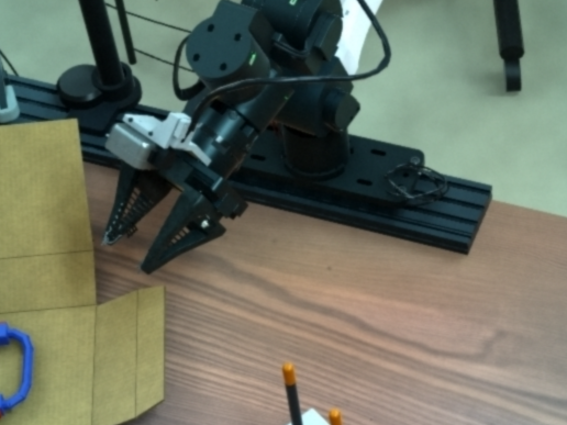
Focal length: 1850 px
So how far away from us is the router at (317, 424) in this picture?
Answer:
~1.61 m
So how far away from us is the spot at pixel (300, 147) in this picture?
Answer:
~1.75 m
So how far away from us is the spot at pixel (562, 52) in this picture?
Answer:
~3.02 m
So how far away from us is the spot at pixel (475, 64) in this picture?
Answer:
~3.02 m
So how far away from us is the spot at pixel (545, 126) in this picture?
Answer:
~2.92 m
